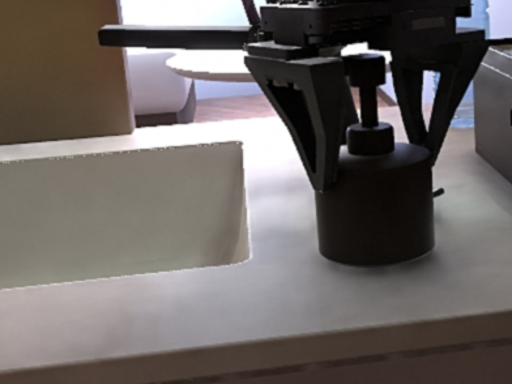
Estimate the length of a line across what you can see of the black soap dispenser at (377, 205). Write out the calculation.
Real size ≈ 6.6 cm
Endpoints: (316, 208), (433, 203)
Apparent size = √((433 − 316)² + (208 − 203)²) = 117 px
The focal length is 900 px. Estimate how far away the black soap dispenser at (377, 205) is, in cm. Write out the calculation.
Depth = focal length × real size ÷ apparent size = 900 × 6.6 ÷ 117 = 50.8 cm
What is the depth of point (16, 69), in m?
0.883
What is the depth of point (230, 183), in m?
0.861
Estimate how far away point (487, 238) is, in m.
0.546
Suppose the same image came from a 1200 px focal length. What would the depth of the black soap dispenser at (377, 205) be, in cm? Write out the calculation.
Depth = focal length × real size ÷ apparent size = 1200 × 6.6 ÷ 117 = 67.7 cm
